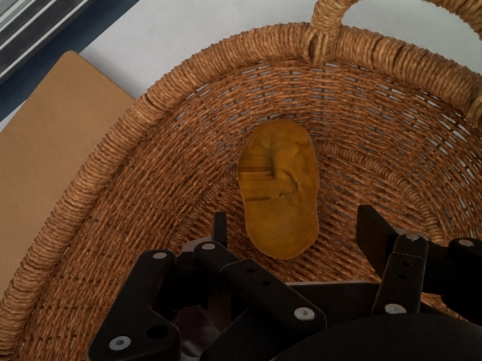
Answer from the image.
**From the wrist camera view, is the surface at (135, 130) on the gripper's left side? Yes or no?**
yes

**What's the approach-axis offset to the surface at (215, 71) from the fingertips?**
Close to 6.3 centimeters.

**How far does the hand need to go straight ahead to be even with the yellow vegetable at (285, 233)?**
Still 2.1 centimeters.

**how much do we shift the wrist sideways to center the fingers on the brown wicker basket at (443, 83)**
Should be 8.0 centimeters to the right.

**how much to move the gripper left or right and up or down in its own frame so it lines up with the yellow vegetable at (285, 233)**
The gripper should go 0.2 centimeters to the right and 1.7 centimeters down.

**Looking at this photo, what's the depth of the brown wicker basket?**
Roughly 21.3 centimeters.

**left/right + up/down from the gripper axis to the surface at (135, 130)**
The in-plane displacement from the gripper axis to the surface at (135, 130) amounts to 8.8 centimeters to the left and 3.8 centimeters up.

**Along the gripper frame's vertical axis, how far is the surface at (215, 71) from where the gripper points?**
The TCP, moving up or down in the gripper's frame to center on the surface at (215, 71), needs to go 7.2 centimeters up.

